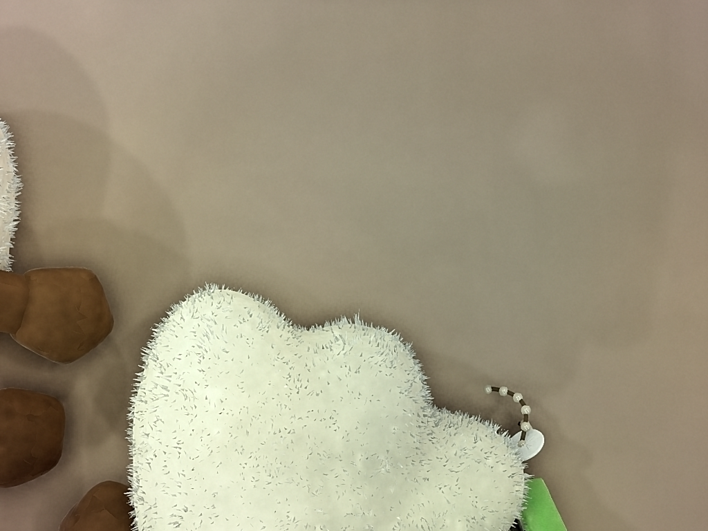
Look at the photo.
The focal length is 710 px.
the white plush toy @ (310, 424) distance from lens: 4.6 inches
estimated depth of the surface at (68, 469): 6.0 inches
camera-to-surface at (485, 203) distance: 5.9 inches
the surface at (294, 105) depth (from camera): 5.8 inches
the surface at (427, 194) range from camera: 5.9 inches
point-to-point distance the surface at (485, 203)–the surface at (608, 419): 2.2 inches
